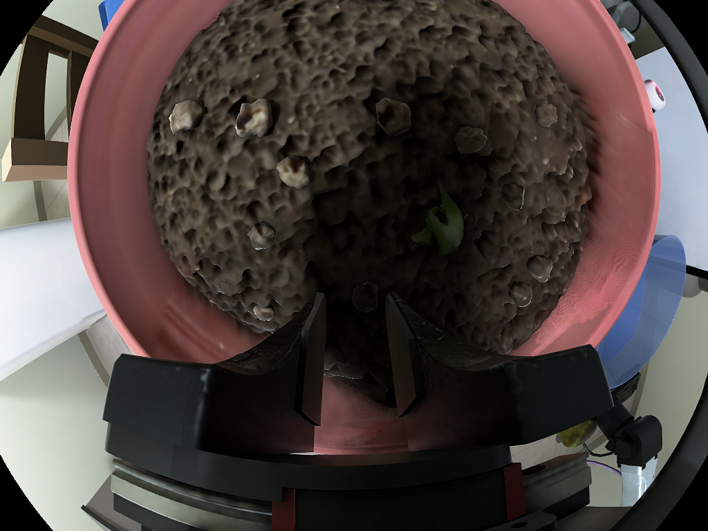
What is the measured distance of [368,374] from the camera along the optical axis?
167 millimetres

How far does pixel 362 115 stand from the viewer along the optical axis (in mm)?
120

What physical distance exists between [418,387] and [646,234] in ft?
0.49

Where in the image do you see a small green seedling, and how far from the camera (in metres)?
(451, 236), 0.133 metres

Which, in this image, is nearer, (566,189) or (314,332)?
(314,332)

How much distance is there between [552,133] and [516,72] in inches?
1.62

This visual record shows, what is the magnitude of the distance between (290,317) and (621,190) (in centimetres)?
21.5

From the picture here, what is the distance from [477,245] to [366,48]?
12.3 centimetres

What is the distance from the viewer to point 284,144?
123 millimetres

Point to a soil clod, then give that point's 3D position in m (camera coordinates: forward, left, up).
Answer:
(364, 303), at (0.140, -0.005, -0.020)

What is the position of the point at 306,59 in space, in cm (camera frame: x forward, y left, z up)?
(11.1, 2.4, 10.4)

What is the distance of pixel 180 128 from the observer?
111mm

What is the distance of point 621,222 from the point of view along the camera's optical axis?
10.5cm

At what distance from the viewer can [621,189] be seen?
10.1 cm

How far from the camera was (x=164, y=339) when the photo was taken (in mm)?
131

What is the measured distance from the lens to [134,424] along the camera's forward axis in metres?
0.03

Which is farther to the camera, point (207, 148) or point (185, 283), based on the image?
point (185, 283)

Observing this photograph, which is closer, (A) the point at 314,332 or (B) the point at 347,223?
(A) the point at 314,332

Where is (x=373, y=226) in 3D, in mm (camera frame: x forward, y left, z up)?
(141, -10, 20)
